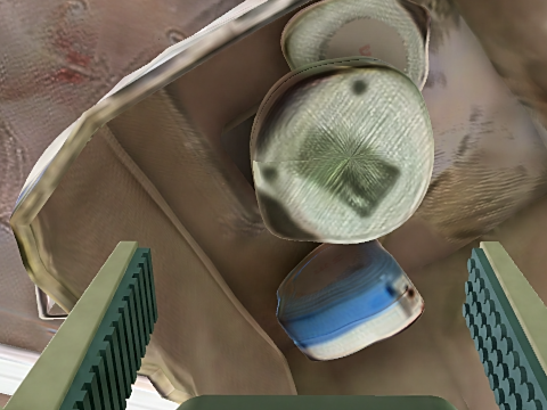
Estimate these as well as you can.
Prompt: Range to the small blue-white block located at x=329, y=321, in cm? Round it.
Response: 26 centimetres

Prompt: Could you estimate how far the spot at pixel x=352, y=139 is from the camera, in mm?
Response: 228 millimetres

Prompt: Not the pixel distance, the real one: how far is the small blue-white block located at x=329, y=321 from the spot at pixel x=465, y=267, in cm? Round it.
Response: 8 centimetres

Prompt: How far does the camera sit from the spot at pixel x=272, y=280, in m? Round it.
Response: 0.31 metres

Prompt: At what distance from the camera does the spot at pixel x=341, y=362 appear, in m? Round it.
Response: 0.30 metres

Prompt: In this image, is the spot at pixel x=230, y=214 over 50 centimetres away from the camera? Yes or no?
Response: No

